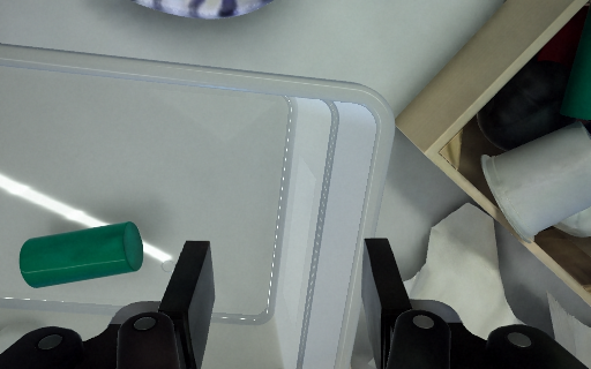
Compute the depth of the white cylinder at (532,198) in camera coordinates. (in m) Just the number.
0.214
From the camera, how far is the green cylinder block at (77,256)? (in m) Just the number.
0.258
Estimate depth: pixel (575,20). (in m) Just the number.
0.210
